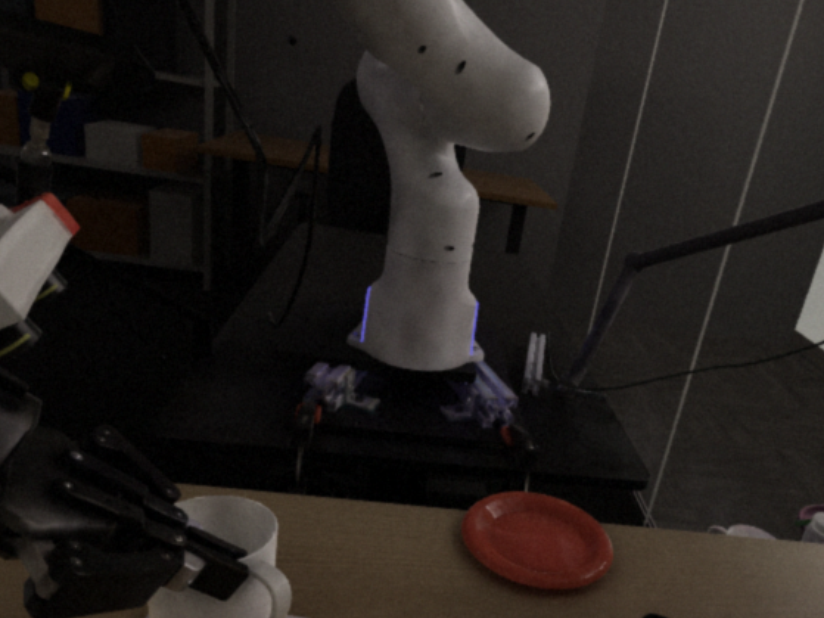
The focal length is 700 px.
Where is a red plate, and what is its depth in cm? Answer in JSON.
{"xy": [541, 556], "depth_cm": 60.2}
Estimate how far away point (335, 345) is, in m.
0.933
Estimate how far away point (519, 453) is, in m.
0.836
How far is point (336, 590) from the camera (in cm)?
52.5
